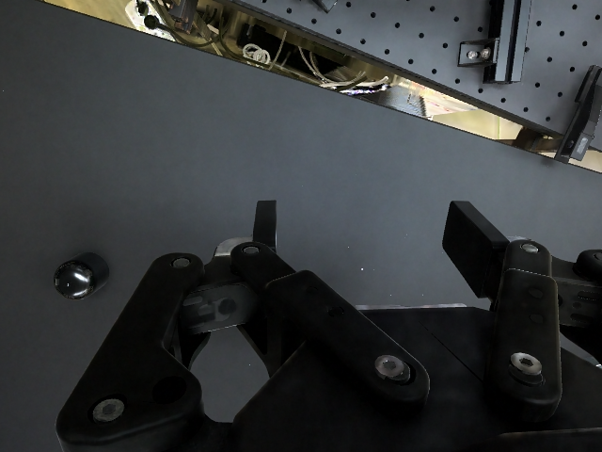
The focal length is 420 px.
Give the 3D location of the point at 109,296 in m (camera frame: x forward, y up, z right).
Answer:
(0.564, -0.094, -0.258)

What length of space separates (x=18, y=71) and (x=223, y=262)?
1.737 ft

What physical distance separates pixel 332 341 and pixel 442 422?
0.024m

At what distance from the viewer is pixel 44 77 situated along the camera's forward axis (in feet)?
1.651

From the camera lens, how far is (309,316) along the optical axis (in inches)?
3.46

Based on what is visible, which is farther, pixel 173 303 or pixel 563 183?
pixel 563 183

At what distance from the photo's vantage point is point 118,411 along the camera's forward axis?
7.1 cm

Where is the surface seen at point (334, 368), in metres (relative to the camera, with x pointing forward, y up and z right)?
(0.083, -0.028, 0.007)

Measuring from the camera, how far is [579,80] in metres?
0.490

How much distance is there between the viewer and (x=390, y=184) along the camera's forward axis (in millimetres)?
533

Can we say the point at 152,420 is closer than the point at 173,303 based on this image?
Yes

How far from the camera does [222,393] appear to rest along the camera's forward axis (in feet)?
1.956

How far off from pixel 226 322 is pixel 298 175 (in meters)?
0.420

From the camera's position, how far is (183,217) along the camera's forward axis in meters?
0.541

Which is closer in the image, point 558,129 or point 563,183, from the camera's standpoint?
point 558,129

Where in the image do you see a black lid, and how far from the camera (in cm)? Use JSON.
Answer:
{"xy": [88, 268], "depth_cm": 51.4}

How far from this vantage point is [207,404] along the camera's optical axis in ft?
1.968

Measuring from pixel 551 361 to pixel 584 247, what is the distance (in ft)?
1.897
